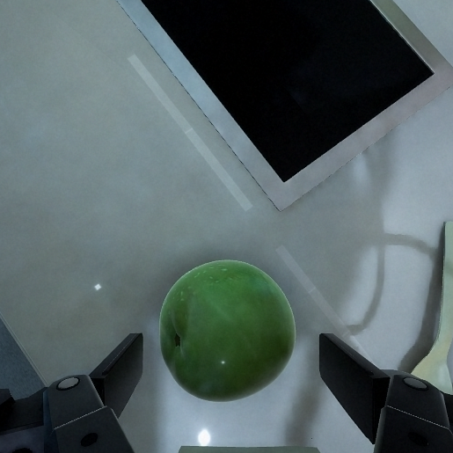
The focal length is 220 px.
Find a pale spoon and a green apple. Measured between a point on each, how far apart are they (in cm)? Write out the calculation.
Pale spoon: pixel (436, 360), depth ≈ 15.2 cm
Green apple: pixel (222, 347), depth ≈ 9.0 cm
Gap in the image plane ≈ 15.2 cm
Depth gap = 15.2 − 9.0 = 6.2 cm
Total distance = √(gap in the image plane² + depth gap²) = √(15.2² + 6.2²) = 16.4 cm
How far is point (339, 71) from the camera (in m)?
0.240
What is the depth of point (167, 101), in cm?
17.3
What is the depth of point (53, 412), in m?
0.054
